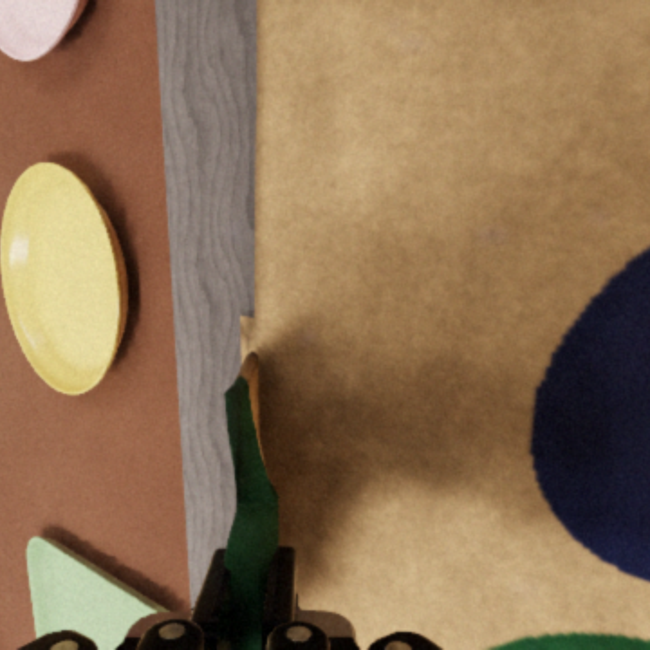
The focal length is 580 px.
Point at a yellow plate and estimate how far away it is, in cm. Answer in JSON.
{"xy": [55, 334], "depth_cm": 52.2}
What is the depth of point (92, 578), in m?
0.548
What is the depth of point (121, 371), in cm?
46.8
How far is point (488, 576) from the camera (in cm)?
15.8
